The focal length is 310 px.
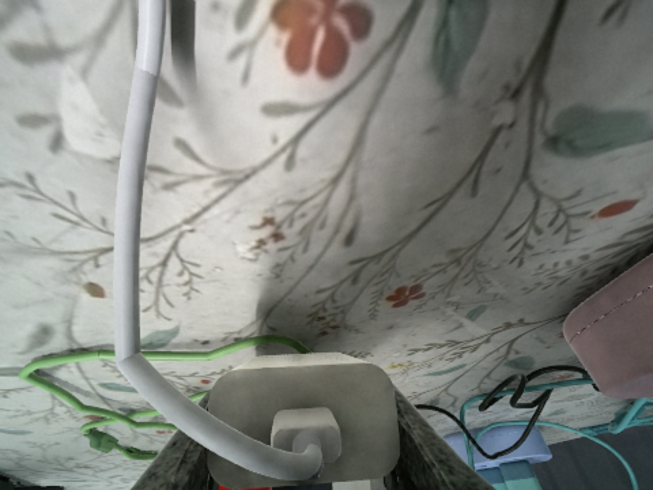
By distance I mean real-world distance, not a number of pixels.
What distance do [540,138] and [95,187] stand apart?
0.314 ft

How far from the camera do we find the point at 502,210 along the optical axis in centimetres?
8.6

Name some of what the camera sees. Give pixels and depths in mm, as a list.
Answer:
- white cable [129, 184]: 41 mm
- black usb cable [482, 407]: 215 mm
- green cable [104, 438]: 207 mm

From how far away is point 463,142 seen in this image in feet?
0.223

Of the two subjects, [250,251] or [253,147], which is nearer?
[253,147]

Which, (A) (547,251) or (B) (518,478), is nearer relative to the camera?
(A) (547,251)

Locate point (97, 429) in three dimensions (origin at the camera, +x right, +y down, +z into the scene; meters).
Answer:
(-0.155, 0.124, 0.199)

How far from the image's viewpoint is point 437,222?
86mm

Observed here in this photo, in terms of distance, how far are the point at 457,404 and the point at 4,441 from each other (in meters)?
0.327

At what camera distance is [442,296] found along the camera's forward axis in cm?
11.7

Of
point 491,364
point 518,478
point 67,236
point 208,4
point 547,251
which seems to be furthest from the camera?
point 518,478

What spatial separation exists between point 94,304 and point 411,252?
0.330ft

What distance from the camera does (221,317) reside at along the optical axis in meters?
0.110

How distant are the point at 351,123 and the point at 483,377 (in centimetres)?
20.0

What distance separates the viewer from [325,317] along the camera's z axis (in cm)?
11.9

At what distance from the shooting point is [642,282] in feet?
0.349

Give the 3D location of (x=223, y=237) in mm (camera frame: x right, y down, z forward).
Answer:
(-27, -2, 79)

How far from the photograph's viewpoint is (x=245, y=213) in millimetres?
74
